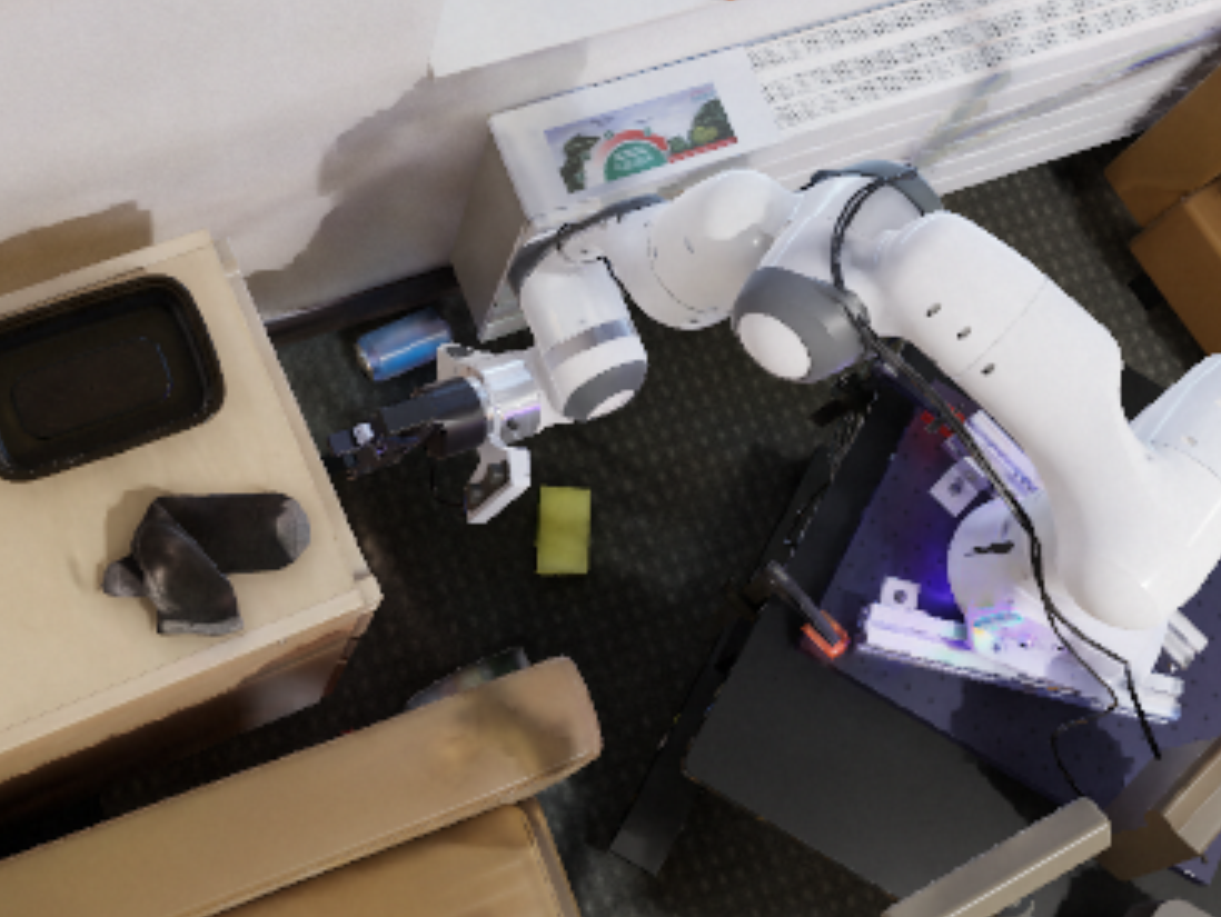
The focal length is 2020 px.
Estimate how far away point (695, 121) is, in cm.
221.4
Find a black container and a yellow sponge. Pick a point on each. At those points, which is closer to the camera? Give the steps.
Black container: pixel (21, 378), depth: about 184.9 cm
Yellow sponge: pixel (565, 518), depth: about 266.5 cm
Depths: 184.9 < 266.5
Answer: black container
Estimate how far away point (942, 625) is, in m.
1.90
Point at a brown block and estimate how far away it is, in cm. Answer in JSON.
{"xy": [1202, 795], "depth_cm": 169.6}
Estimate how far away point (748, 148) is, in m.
2.22
